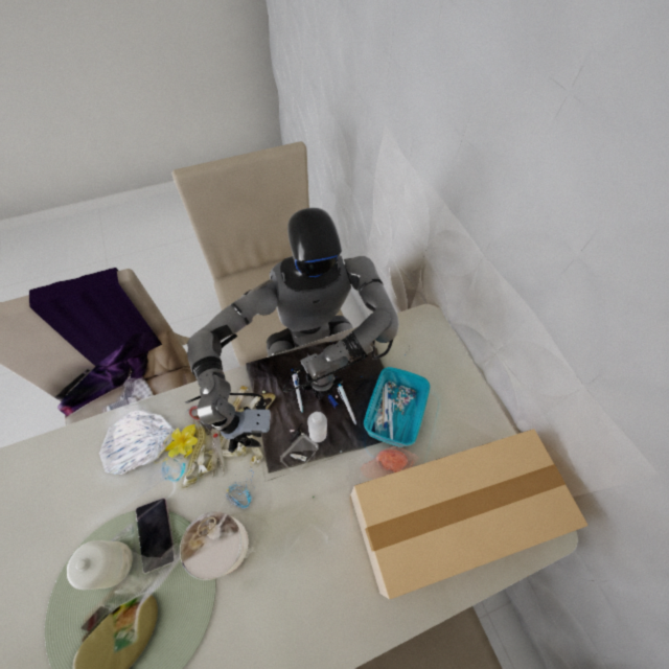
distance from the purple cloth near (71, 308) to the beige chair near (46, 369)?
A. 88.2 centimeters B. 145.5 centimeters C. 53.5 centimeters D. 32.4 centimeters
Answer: D. 32.4 centimeters
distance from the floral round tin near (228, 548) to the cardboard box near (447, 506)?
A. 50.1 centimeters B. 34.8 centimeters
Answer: A. 50.1 centimeters
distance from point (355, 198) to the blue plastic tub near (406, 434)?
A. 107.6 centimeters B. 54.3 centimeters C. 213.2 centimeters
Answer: A. 107.6 centimeters
